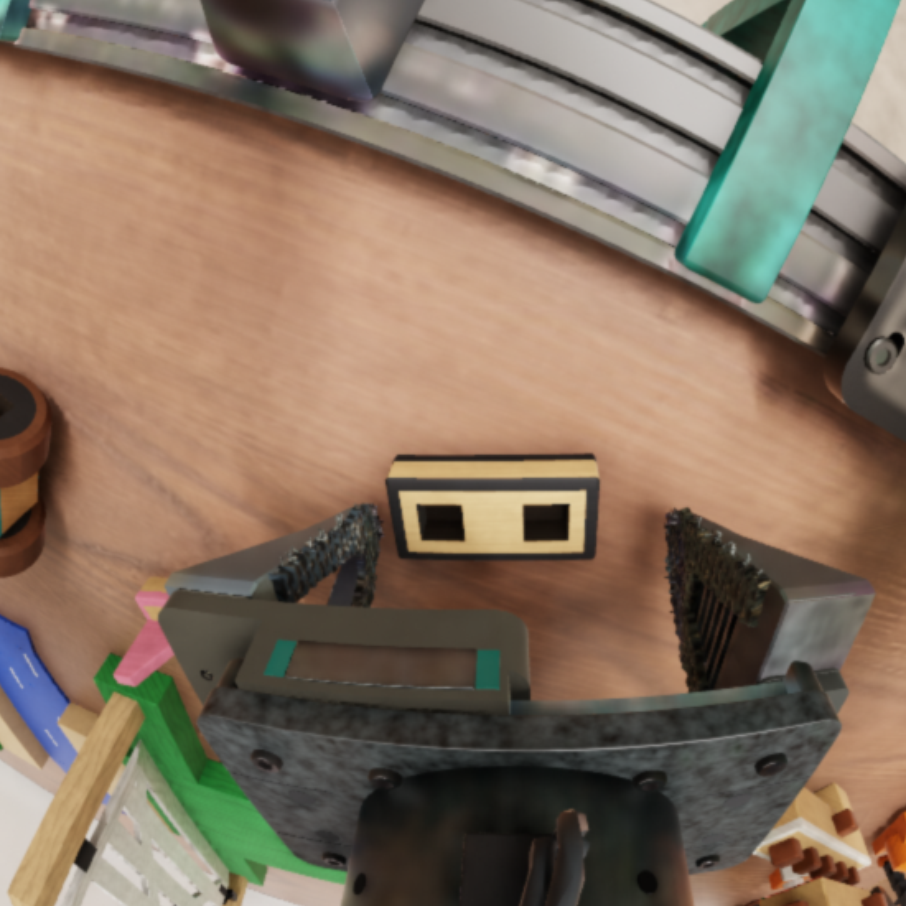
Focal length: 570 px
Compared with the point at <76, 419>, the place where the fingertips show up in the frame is lower.
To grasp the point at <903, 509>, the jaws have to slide right.
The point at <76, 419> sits 7.0 inches from the gripper's fingertips.
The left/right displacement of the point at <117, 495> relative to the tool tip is 6.5 inches left.
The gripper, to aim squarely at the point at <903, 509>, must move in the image down.
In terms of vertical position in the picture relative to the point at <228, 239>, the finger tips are further down.
